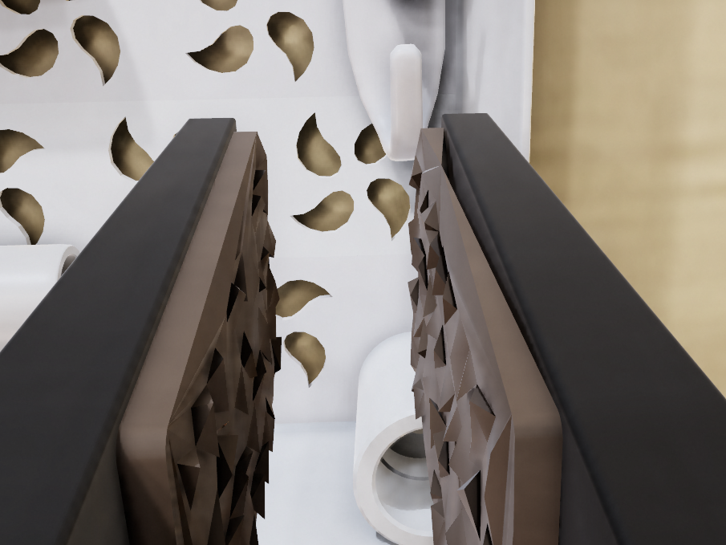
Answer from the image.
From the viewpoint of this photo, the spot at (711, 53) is 5in away.
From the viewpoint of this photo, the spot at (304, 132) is 6in away.
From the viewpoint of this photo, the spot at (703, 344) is 6in away.
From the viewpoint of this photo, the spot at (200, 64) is 5in away.
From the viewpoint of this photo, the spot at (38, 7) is 5in away.
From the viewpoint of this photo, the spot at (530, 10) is 4in away.
